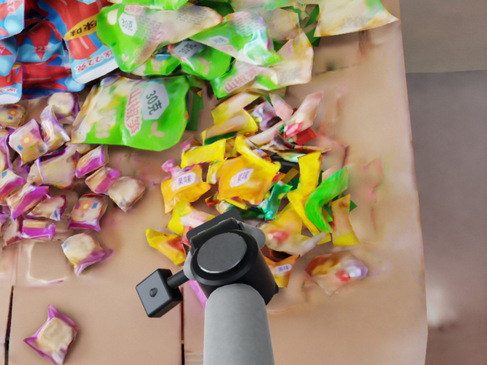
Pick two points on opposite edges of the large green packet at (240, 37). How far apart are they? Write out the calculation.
Actual size ≈ 6.6 cm
Endpoints: (233, 56), (253, 10)
Size in the image = √((253 − 233)² + (56 − 10)²) = 50 px
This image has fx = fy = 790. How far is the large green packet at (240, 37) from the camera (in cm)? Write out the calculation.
Depth = focal length × actual size / size in the image = 790 × 6.6 / 50 = 104.3 cm
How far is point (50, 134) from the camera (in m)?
1.057
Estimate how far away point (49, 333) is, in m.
0.978
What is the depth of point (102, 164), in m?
1.026
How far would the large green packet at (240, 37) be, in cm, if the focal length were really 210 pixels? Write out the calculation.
Depth = focal length × actual size / size in the image = 210 × 6.6 / 50 = 27.7 cm
